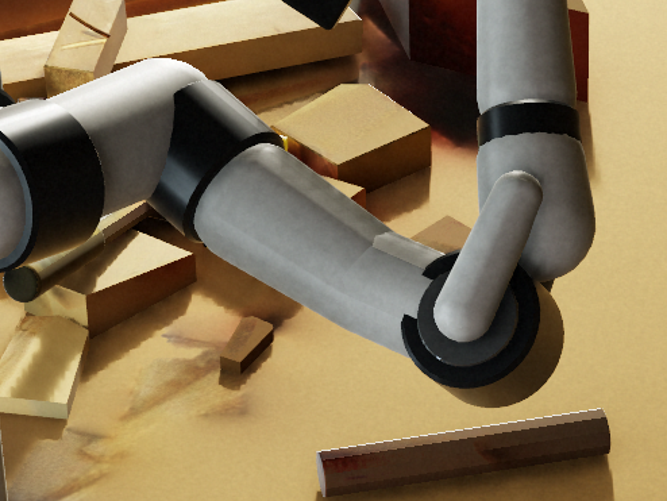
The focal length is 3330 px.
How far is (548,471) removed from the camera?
249.2 cm

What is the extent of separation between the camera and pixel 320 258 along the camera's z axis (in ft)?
6.727

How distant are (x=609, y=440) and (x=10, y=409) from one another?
46.4 centimetres

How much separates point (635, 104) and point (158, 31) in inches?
16.83

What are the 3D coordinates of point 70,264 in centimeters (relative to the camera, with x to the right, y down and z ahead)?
(-20.5, 1.1, 260.2)

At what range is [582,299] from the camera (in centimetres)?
268.2

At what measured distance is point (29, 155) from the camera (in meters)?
1.993

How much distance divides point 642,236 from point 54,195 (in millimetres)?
865

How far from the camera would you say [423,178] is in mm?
2841

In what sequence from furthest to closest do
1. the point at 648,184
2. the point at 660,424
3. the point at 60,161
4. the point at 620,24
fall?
the point at 620,24 → the point at 648,184 → the point at 660,424 → the point at 60,161

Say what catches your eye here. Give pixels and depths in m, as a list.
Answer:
- dark brown bar [586, 428]: 2.485 m
- offcut [33, 372]: 2.595 m

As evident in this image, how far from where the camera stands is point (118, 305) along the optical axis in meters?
2.663

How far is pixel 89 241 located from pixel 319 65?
0.439m

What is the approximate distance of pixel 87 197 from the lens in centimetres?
202.2

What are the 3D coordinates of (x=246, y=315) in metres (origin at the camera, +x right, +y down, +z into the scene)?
(-0.070, 0.052, 2.678)

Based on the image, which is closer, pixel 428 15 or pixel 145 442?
pixel 145 442

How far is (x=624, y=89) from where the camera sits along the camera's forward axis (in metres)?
2.954

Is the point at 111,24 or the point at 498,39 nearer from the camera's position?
the point at 498,39
